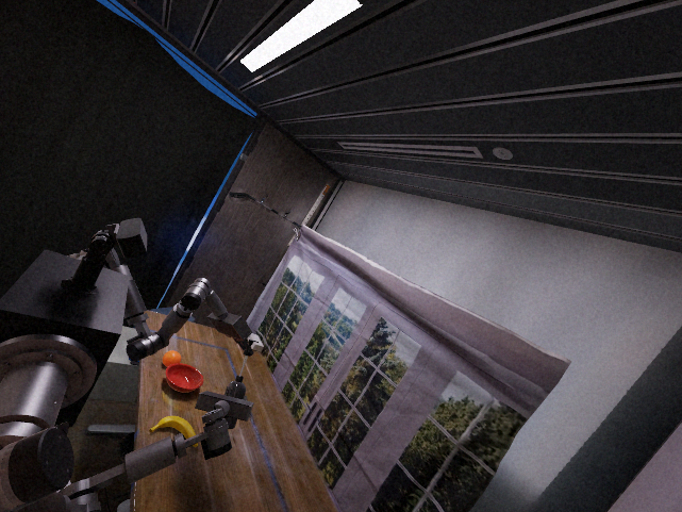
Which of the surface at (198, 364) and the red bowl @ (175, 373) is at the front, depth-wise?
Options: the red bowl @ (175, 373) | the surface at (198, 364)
the red bowl @ (175, 373)
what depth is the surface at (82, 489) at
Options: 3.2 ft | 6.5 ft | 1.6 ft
1.6 ft
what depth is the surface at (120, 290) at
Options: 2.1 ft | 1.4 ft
2.1 ft
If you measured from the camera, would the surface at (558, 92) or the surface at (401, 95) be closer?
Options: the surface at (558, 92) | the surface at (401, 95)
the surface at (558, 92)
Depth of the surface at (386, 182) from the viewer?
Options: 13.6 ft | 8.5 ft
8.5 ft
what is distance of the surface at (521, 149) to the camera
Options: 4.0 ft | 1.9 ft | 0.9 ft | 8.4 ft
4.0 ft
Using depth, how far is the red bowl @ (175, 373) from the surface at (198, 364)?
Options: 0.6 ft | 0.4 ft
0.6 ft
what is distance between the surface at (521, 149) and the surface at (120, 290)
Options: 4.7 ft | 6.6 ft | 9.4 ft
4.7 ft
